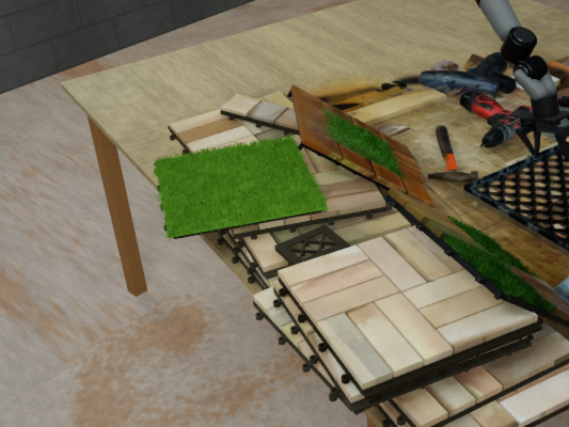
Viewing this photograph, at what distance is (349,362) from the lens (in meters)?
1.154

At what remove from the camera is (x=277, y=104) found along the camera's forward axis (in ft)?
6.487

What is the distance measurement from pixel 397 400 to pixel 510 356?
0.200m

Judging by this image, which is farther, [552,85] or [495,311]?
[552,85]

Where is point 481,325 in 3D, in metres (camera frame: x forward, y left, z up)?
(1.197, -0.293, -0.166)

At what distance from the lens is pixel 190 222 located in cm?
149.5

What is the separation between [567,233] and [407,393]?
570mm

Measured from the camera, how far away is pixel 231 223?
4.930 feet

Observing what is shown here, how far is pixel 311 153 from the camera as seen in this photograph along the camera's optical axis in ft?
5.684

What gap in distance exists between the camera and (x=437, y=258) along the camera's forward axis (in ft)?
4.403

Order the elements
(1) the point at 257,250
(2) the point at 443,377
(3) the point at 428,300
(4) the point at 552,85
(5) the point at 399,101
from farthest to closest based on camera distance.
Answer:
1. (5) the point at 399,101
2. (4) the point at 552,85
3. (1) the point at 257,250
4. (3) the point at 428,300
5. (2) the point at 443,377

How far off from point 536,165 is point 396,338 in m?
0.773

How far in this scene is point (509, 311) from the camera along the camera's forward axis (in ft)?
3.997

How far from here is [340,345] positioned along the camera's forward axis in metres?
1.185

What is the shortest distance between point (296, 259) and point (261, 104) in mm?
607

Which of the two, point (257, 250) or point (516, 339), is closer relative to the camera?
point (516, 339)

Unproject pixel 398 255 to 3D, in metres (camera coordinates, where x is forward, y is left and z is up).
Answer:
(1.358, -0.192, -0.071)
